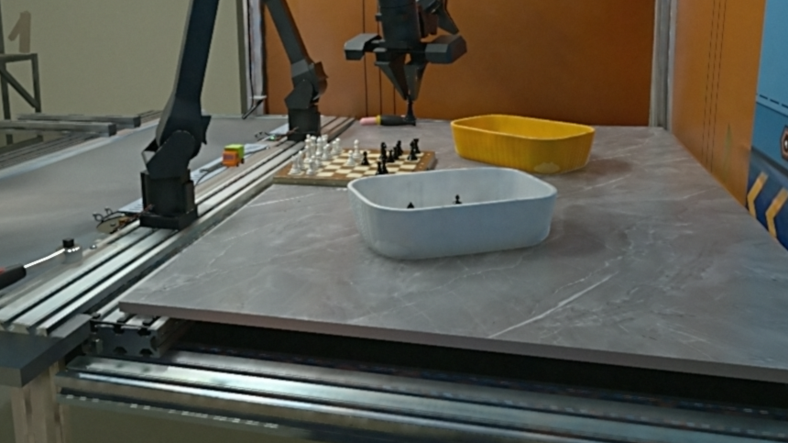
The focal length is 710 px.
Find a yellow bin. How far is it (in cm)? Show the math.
Position in the image: (500, 134)
Endpoints: (452, 135), (590, 153)
Apparent size = √((590 − 452)² + (153 − 135)²) = 139 px
Real size ≈ 24.1 cm
Depth = focal length × real size ÷ apparent size = 710 × 24.1 ÷ 139 = 123.1 cm
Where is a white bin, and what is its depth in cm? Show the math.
Position in the image: (498, 210)
Endpoints: (354, 220), (555, 203)
Apparent size = √((555 − 354)² + (220 − 203)²) = 202 px
Real size ≈ 24.1 cm
Depth = focal length × real size ÷ apparent size = 710 × 24.1 ÷ 202 = 84.7 cm
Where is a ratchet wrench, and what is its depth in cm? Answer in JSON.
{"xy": [69, 256], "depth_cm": 83.2}
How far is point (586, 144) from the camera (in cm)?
121.7
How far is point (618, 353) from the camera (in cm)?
60.2
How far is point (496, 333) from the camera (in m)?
0.640
